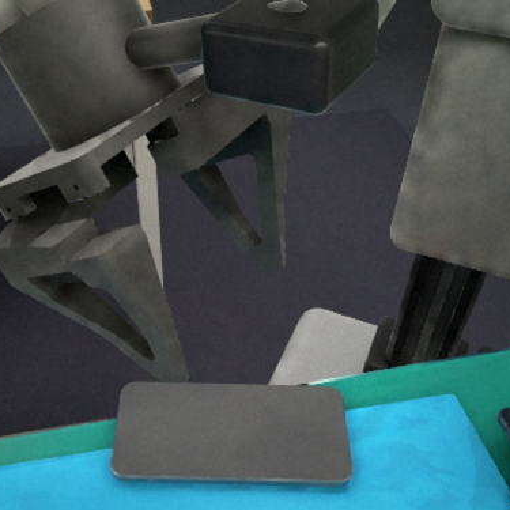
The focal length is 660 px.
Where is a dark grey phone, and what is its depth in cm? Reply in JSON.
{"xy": [280, 419], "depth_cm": 43.6}
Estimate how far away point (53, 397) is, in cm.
141.5
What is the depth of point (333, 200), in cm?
193.1
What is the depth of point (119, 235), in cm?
22.4
